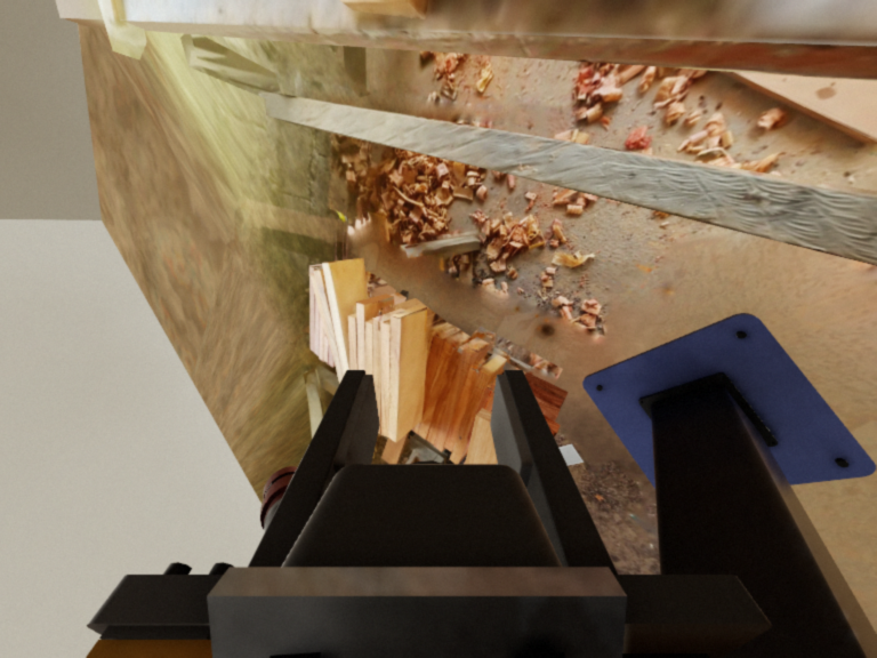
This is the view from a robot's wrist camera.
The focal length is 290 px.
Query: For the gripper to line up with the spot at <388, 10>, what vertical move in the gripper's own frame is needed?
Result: That's 18 cm up, gripper frame.
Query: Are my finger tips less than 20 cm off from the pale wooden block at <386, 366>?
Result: no
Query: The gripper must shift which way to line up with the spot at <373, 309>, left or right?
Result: Left for the spot at <373, 309>.
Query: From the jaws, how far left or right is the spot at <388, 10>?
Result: It's 4 cm to the left.
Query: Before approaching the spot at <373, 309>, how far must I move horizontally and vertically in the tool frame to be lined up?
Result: You'd move 11 cm to the left and 15 cm down.
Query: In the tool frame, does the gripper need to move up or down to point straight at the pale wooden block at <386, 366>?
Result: Go down.
